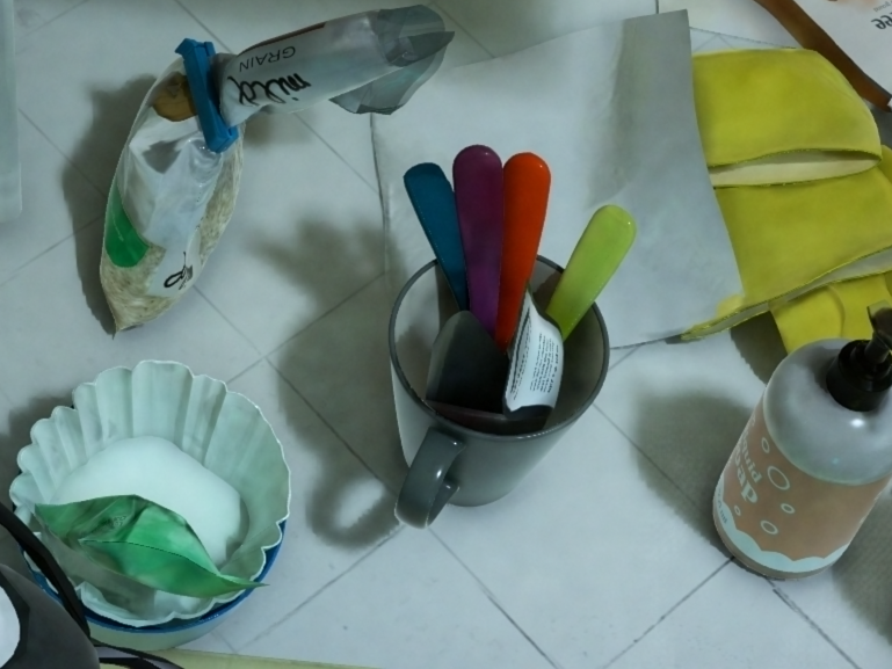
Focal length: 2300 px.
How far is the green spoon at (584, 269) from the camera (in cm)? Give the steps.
True size ~ 2.1 cm
Edge pixels: (568, 260), (606, 283)
Size in the image = sqrt((606 - 568)**2 + (283 - 260)**2) = 44 px
Distance from the camera = focal length * true size / size in the image = 2300 * 2.1 / 44 = 109.8 cm
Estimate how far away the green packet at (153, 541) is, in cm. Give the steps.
True size ~ 3.3 cm
Edge pixels: (138, 580), (166, 508)
Size in the image = sqrt((166 - 138)**2 + (580 - 508)**2) = 77 px
Distance from the camera = focal length * true size / size in the image = 2300 * 3.3 / 77 = 98.6 cm
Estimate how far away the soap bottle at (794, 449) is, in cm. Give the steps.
True size ~ 6.5 cm
Edge pixels: (748, 423), (878, 498)
Size in the image = sqrt((878 - 748)**2 + (498 - 423)**2) = 150 px
Distance from the camera = focal length * true size / size in the image = 2300 * 6.5 / 150 = 99.7 cm
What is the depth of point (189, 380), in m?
1.019
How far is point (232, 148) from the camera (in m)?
1.099
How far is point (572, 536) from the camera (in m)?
1.069
